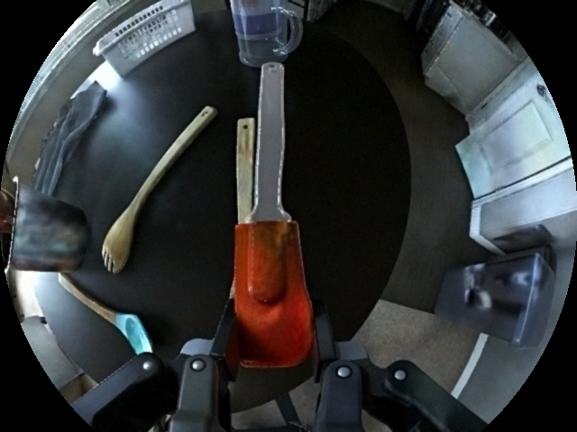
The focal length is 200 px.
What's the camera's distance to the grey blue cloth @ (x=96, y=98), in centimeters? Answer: 27.6
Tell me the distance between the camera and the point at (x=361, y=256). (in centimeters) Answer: 23.1
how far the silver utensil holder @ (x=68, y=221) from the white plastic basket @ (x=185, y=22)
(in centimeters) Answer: 54.1
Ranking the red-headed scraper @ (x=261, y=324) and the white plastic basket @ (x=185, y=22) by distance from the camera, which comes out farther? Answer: white plastic basket
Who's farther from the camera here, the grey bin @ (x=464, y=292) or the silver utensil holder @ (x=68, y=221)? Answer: grey bin
